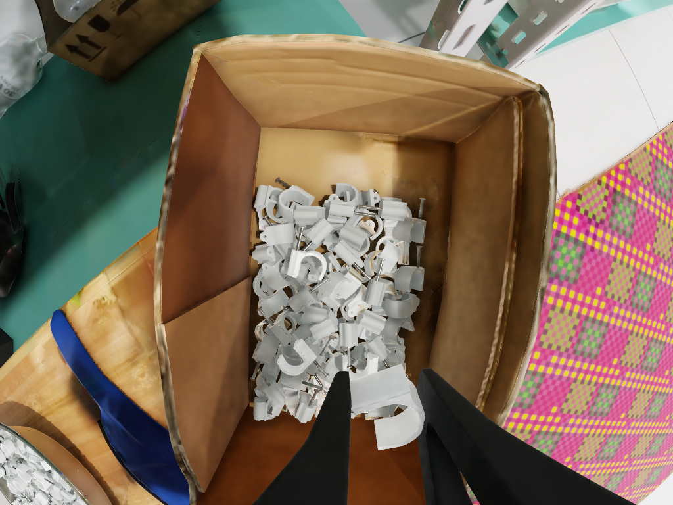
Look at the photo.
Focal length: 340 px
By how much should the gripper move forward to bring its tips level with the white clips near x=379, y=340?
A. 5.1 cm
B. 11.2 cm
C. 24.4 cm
B.
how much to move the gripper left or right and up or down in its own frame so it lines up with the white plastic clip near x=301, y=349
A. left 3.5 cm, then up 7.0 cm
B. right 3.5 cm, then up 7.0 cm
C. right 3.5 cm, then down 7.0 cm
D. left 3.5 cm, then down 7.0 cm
D.
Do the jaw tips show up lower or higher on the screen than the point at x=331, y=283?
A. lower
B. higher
A.
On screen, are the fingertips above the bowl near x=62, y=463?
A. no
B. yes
B.
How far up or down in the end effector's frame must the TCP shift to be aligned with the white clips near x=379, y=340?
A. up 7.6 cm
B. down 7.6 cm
B.
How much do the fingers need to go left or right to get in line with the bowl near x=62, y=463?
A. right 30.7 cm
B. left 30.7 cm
B.
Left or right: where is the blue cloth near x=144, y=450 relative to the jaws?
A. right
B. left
B.
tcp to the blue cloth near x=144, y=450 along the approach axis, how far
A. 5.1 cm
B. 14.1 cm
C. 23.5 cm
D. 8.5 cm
D.
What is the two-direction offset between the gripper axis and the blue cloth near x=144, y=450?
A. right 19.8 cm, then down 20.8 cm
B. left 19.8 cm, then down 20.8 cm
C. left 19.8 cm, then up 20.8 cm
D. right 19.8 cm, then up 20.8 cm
B.
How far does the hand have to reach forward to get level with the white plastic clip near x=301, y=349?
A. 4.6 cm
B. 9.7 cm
B.
